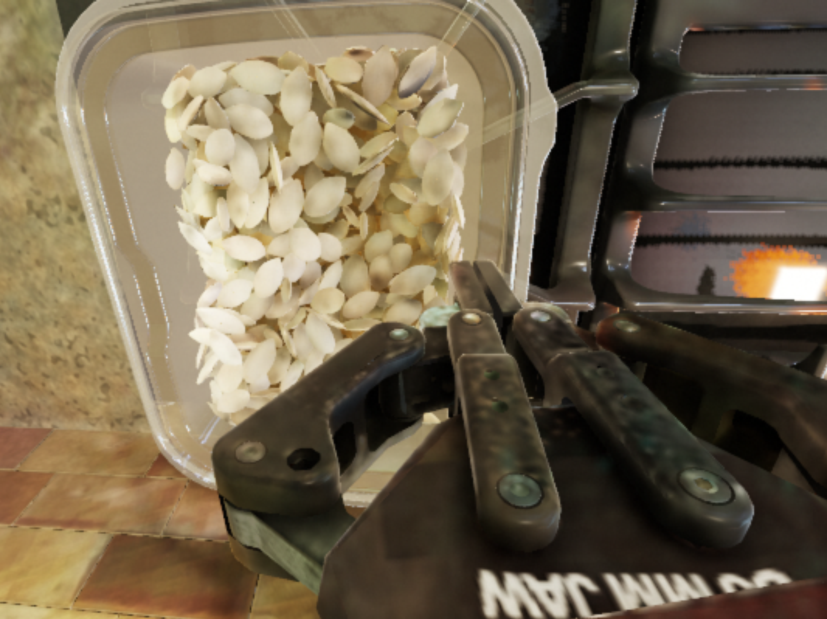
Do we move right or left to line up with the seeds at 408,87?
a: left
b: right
a
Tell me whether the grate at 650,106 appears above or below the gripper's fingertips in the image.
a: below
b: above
b
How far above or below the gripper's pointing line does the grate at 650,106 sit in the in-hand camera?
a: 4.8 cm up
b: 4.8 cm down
a
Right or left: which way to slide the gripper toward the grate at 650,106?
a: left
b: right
b
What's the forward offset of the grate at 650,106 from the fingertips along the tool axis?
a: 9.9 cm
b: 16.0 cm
a
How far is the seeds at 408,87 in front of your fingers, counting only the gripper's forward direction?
1.0 cm
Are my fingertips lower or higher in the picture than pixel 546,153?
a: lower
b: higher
a
